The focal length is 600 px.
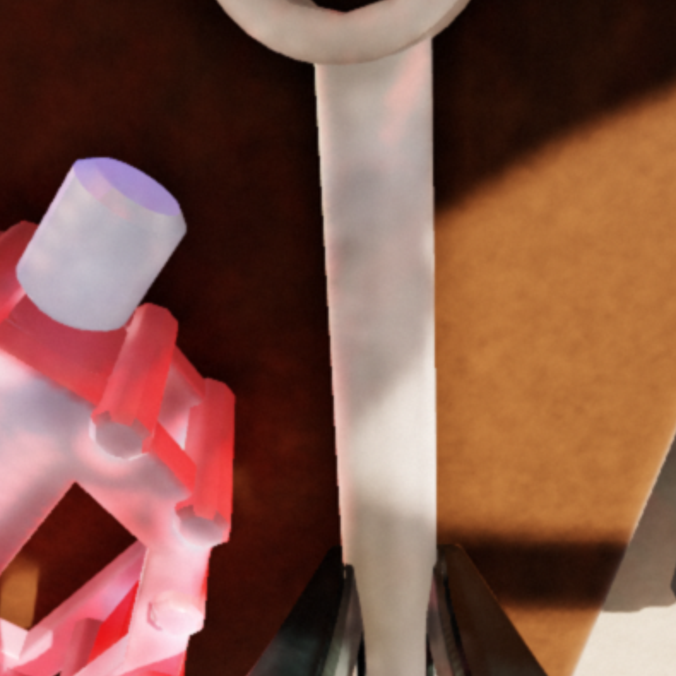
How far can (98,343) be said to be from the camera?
7.3 centimetres

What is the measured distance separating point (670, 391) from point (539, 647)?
57 millimetres

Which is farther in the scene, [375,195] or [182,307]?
[182,307]

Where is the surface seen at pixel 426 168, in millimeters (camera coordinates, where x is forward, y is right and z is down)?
(63, 10, -18)

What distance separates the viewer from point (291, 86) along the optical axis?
73mm

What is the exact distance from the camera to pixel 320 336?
8.7 cm

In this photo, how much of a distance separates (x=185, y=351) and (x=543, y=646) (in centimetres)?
8.6

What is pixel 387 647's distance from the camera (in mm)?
94

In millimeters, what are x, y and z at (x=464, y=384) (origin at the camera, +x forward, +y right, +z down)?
(89, 19, 7)

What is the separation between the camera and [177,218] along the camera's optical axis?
0.066m

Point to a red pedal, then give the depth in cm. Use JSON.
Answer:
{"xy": [41, 384], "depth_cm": 6.3}

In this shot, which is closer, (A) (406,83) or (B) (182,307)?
(A) (406,83)

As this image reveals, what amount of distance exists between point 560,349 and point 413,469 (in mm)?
28

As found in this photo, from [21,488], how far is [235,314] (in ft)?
0.109

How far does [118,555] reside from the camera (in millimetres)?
108

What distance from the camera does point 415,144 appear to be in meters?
0.062

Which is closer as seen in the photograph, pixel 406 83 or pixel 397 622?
pixel 406 83

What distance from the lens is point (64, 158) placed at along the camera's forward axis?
7.9 cm
